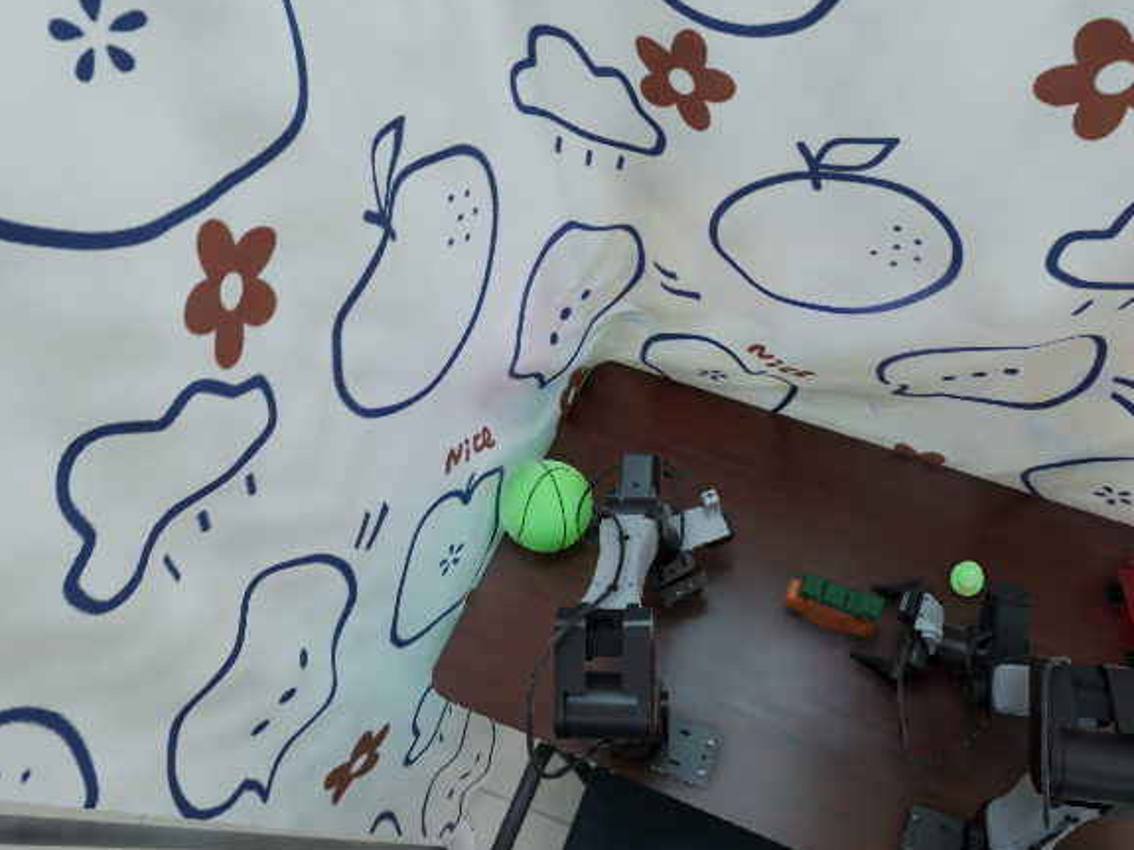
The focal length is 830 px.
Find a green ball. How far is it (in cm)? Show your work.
Position in the image: (547, 507)
Opposite edges: (535, 550), (549, 459)
Size in pixels = √((549 − 535)² + (550 − 459)²) = 92 px
True size ≈ 13.2 cm
Distance from the camera = focal length × true size / size in pixels = 830 × 13.2 / 92 = 119.1 cm
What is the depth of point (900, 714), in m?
1.013
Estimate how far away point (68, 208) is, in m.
0.475
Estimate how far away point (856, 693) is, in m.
1.154
